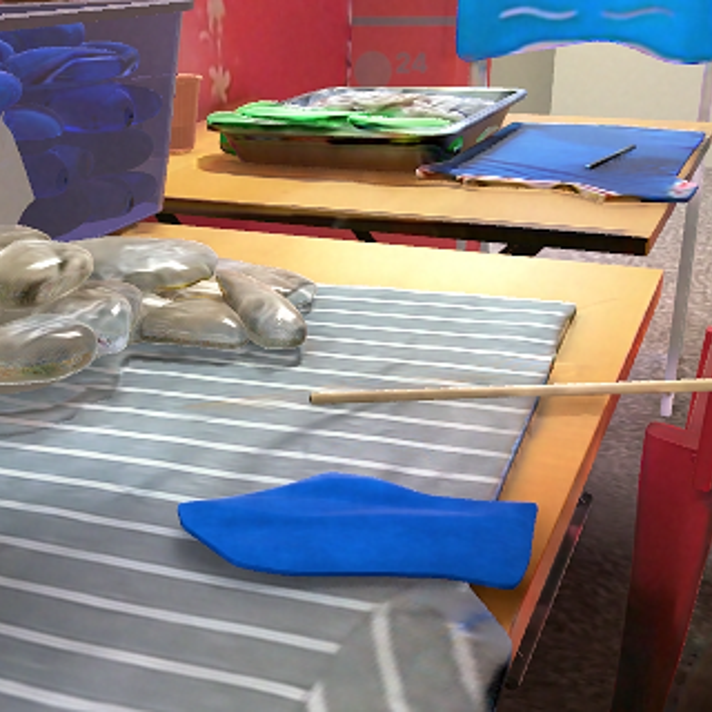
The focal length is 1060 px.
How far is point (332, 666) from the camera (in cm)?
25.5
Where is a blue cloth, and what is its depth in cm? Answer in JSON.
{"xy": [506, 156], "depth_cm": 105.6}
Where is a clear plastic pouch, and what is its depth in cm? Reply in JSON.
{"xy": [47, 359], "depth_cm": 40.2}
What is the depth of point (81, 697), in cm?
24.7
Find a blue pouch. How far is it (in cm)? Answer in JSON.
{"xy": [328, 526], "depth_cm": 30.3}
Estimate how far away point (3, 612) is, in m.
0.28
